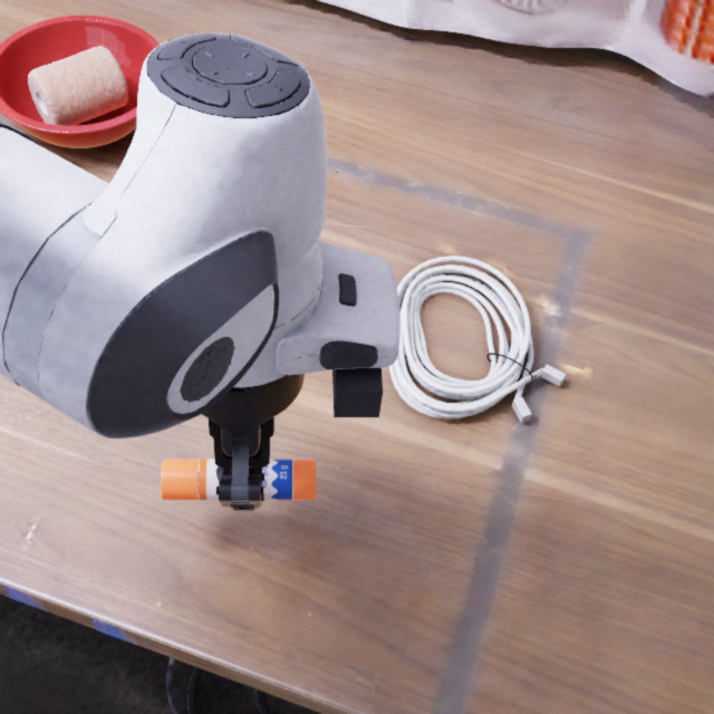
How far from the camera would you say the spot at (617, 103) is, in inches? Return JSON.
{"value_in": 42.1}
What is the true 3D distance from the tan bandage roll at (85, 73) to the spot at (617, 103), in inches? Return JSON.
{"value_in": 20.8}
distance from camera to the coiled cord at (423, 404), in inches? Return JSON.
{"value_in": 32.4}
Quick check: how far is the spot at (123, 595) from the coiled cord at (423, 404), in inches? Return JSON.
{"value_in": 10.6}
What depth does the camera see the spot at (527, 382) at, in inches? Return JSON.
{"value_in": 33.0}
